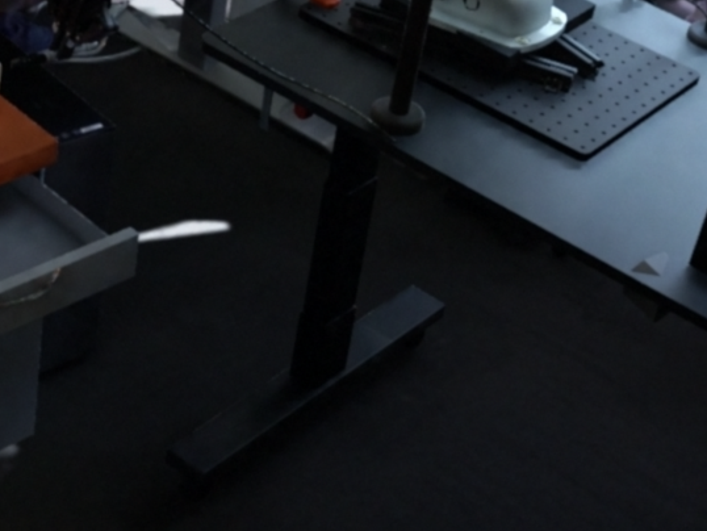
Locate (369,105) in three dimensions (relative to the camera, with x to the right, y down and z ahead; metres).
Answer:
(0.020, -0.199, 2.317)

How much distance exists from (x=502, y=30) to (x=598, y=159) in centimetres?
22.3

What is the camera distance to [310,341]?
2.856 metres

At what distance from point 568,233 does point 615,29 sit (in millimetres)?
526

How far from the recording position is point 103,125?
2729 mm

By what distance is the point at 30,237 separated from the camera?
8.023ft

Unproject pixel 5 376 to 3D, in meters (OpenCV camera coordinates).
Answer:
(-0.496, 0.158, 2.657)

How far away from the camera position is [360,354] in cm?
298.6

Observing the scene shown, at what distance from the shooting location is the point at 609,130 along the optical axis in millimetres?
2330

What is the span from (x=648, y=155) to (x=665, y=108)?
5.04 inches

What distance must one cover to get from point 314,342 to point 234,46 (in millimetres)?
703

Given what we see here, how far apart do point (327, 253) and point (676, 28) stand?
1.972ft

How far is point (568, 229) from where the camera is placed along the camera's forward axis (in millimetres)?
2161

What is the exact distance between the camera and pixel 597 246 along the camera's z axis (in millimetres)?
2142

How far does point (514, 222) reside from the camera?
217.9 centimetres

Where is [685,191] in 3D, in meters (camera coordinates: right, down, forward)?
(0.404, -0.090, 2.266)

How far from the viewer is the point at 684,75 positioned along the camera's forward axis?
2475 mm
